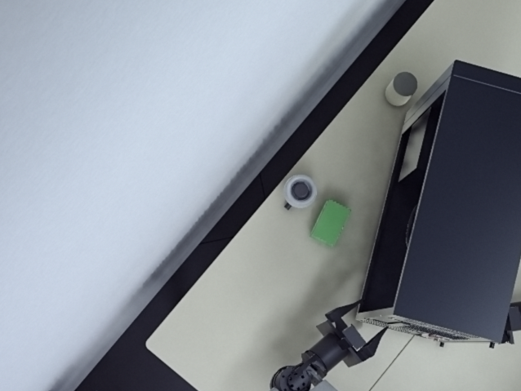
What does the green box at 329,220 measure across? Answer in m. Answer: 0.05
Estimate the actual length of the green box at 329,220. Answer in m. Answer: 0.09
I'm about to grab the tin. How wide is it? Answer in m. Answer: 0.05
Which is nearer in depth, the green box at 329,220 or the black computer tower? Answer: black computer tower
